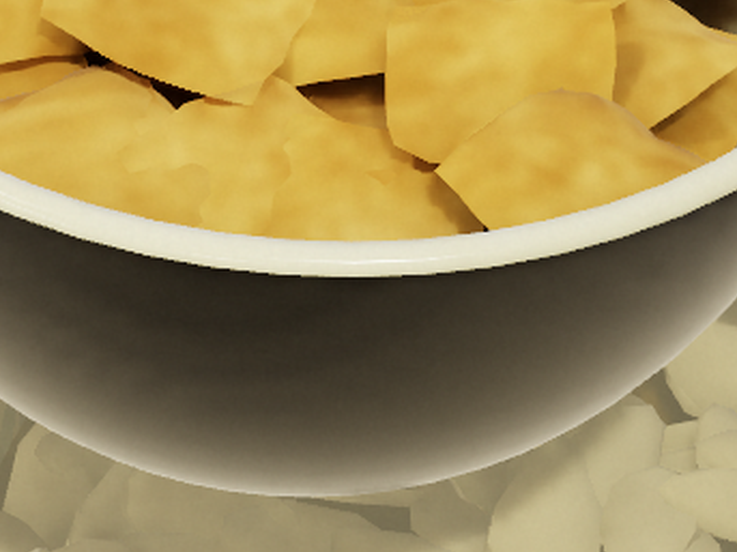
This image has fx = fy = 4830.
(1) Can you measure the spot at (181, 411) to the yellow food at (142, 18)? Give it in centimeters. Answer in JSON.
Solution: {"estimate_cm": 4.3}
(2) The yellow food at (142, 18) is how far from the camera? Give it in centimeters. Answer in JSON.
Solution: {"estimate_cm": 44.4}
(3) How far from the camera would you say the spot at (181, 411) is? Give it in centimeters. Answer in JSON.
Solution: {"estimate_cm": 42.0}
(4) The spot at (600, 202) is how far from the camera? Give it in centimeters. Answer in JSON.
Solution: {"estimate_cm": 42.8}
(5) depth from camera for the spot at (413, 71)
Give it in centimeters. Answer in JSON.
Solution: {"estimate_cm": 44.0}
